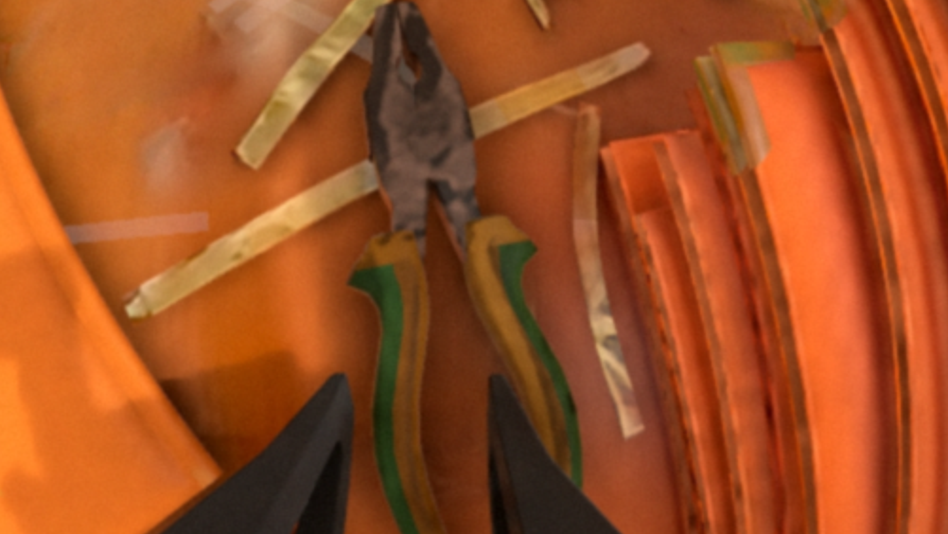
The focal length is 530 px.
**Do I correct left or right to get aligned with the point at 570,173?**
right

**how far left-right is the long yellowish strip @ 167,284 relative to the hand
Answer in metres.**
0.072 m left

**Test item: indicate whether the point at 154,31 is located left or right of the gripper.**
left

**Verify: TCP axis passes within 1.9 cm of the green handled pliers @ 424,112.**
no

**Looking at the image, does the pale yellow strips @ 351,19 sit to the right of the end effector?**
no

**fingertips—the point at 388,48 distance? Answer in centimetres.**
around 9.3 cm

